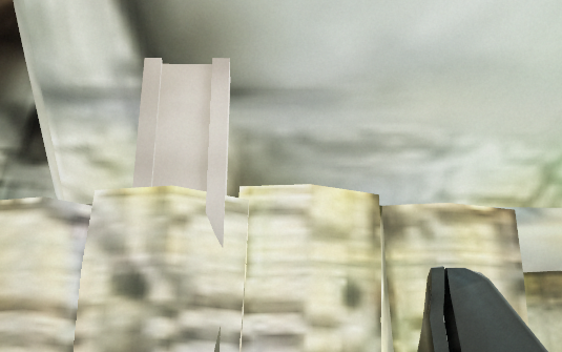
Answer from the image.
Input: From the camera's point of view, is the spot at pixel <487, 303> or the spot at pixel <434, 206> farther away?
1) the spot at pixel <487, 303>
2) the spot at pixel <434, 206>
Output: 2) the spot at pixel <434, 206>
Input: Which of the spot at pixel <207, 44> and the spot at pixel <543, 351> is at the front, depth-wise?
1) the spot at pixel <207, 44>
2) the spot at pixel <543, 351>
Output: 2) the spot at pixel <543, 351>
Input: how far away is the spot at pixel <250, 292> from the spot at pixel <203, 184>
Output: 1.2 centimeters
Input: Along the viewing direction, how far away is the spot at pixel <203, 184>?
1) 6.3 centimeters
2) 11.0 centimeters
Output: 2) 11.0 centimeters
Input: Give me the depth of the spot at pixel <250, 292>.
1) 6.0 centimeters
2) 3.5 centimeters
3) 10.3 centimeters
4) 2.1 centimeters
Output: 3) 10.3 centimeters
